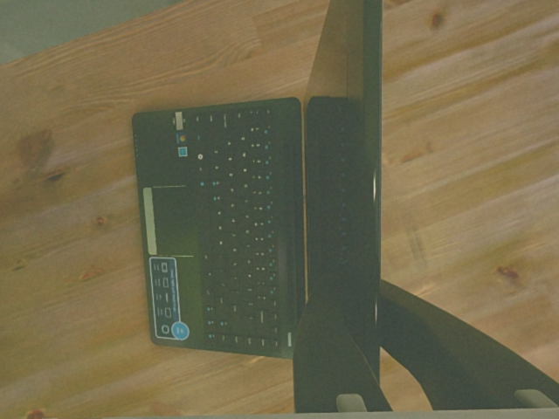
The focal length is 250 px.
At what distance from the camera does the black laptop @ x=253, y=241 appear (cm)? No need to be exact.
approx. 29 cm
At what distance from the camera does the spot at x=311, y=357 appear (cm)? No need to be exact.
approx. 7 cm
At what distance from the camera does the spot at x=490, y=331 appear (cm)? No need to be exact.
approx. 37 cm
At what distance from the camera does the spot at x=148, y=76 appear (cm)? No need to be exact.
approx. 31 cm
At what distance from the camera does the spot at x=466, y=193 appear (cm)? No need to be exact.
approx. 34 cm
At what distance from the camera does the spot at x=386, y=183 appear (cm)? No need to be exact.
approx. 34 cm
